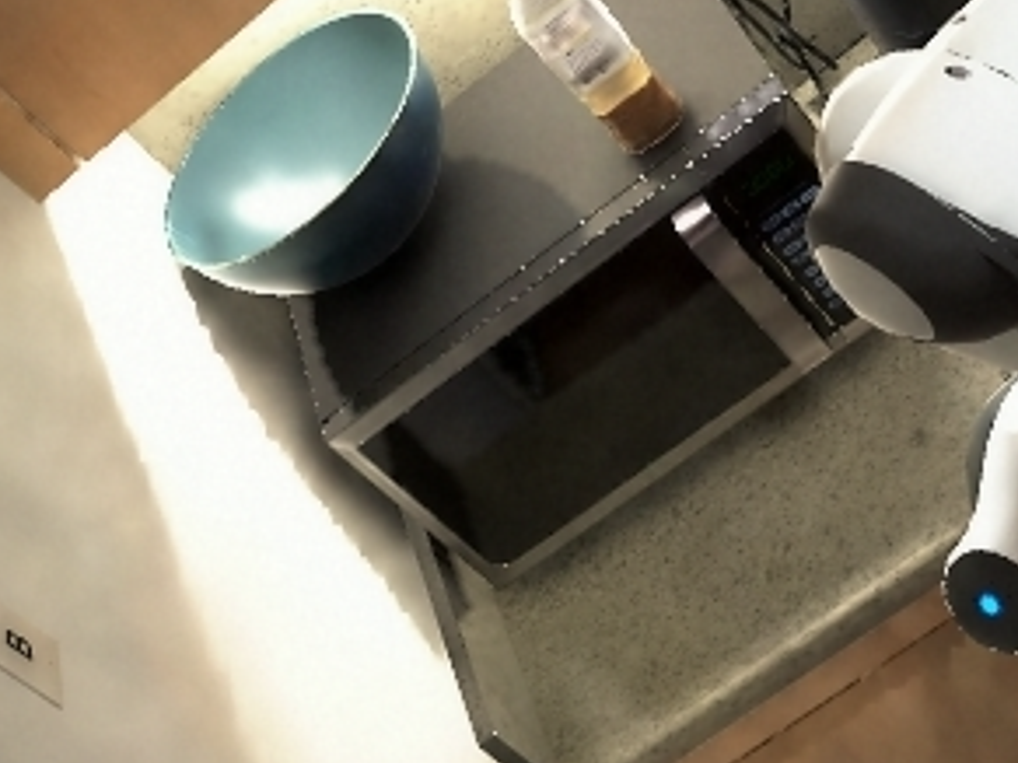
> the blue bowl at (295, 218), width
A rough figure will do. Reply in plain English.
The blue bowl at (295, 218): about 0.3 m.
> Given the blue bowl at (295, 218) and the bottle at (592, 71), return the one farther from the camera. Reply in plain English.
Probably the blue bowl.
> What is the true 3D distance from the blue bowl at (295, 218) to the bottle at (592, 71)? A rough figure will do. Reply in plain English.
My estimate is 0.4 m.
